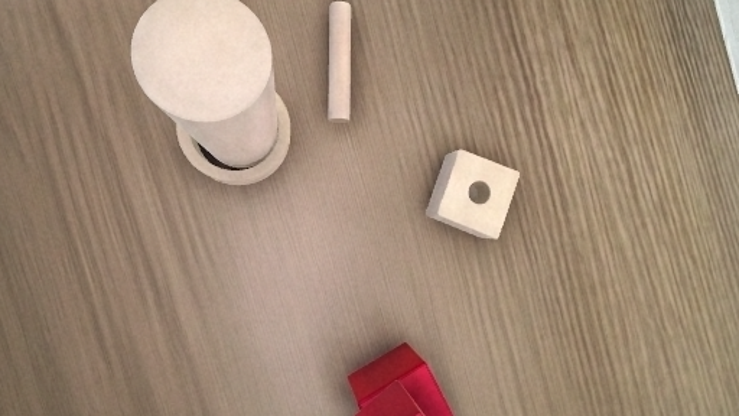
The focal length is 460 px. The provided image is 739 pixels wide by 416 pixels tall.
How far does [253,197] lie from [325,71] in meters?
0.062

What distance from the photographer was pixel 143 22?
97mm

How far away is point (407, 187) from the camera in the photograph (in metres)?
0.203

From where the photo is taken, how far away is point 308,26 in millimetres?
197

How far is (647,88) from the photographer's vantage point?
0.743 feet

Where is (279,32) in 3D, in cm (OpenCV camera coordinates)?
(-3.8, -7.4, 19.5)

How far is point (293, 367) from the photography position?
19.3cm

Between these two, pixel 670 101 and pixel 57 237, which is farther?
pixel 670 101

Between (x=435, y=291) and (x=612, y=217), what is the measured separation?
9.5 centimetres

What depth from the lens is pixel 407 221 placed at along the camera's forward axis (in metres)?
0.203

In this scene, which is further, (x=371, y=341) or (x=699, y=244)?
(x=699, y=244)

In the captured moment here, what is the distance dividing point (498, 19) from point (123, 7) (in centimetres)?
16.0

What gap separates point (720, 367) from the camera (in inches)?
9.08

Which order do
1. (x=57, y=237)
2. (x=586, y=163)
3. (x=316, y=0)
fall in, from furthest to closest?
(x=586, y=163) > (x=316, y=0) > (x=57, y=237)

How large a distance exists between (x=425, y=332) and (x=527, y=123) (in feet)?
0.350

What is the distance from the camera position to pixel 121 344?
0.593 ft

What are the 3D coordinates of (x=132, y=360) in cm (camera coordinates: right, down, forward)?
(-9.3, 6.0, 18.1)

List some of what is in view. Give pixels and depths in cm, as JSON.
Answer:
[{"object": "red arch block", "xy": [368, 382], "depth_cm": 17.9}, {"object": "thin wooden stick", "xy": [335, 64], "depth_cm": 19.0}, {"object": "wooden ring", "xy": [260, 169], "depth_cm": 17.5}, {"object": "cube", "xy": [477, 198], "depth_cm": 20.4}]
